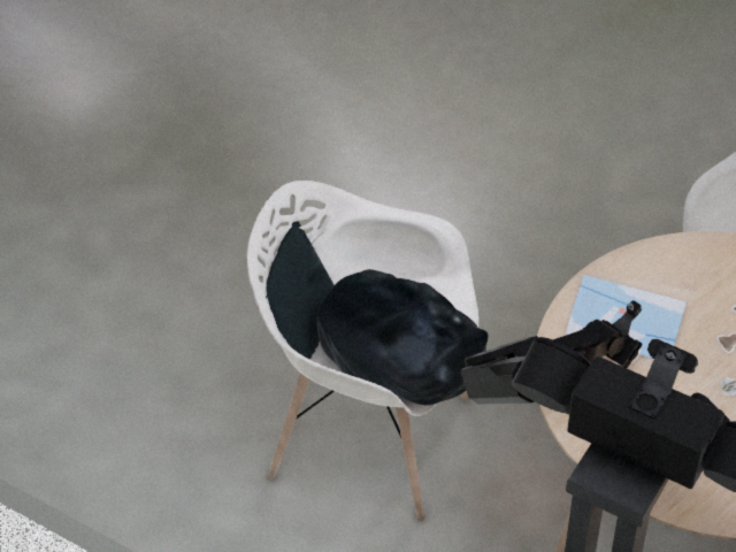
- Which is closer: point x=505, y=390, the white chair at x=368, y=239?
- Point x=505, y=390.
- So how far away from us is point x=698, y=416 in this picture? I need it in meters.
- It's about 3.02 m away.
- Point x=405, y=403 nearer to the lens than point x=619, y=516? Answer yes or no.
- No
